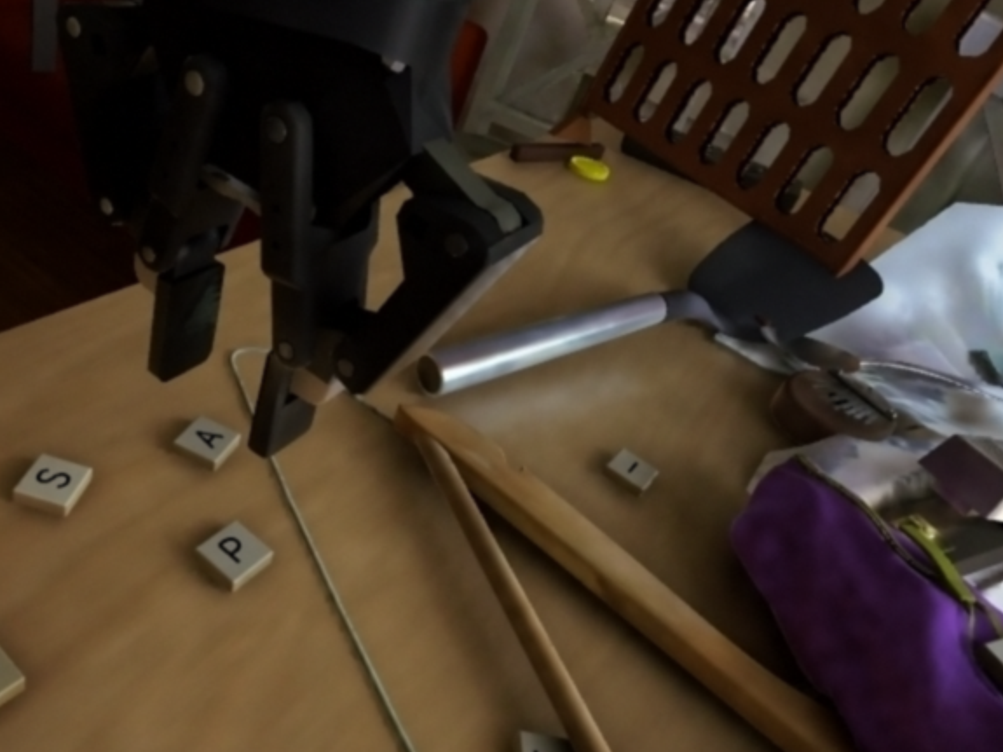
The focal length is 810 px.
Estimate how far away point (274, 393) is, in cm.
21.9
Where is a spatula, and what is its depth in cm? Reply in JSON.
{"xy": [728, 273], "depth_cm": 53.2}
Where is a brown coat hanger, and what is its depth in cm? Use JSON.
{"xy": [560, 531], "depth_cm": 30.3}
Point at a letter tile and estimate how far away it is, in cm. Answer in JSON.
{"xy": [234, 557], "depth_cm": 27.0}
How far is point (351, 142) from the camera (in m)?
0.177
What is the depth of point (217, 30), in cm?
18.6
